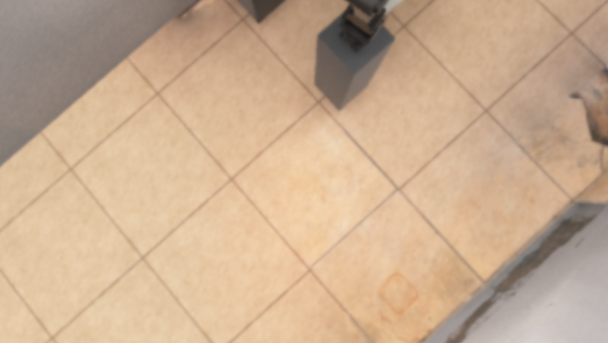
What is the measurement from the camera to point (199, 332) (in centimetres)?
202.0

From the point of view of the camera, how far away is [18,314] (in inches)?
79.21

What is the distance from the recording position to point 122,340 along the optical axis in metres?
2.02

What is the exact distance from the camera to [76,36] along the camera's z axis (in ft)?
5.44

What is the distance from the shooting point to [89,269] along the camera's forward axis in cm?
202.2

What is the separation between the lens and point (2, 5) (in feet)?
4.20
